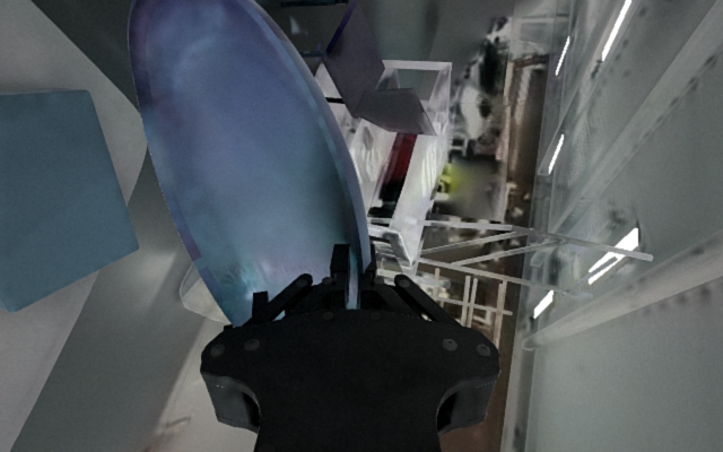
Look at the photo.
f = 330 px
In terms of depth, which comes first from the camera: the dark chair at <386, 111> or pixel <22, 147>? pixel <22, 147>
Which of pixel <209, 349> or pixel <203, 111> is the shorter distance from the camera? pixel <209, 349>
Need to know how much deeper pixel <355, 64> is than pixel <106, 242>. 1230 millimeters
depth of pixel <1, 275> 217 millimeters
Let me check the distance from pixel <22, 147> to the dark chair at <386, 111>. 1483 millimeters
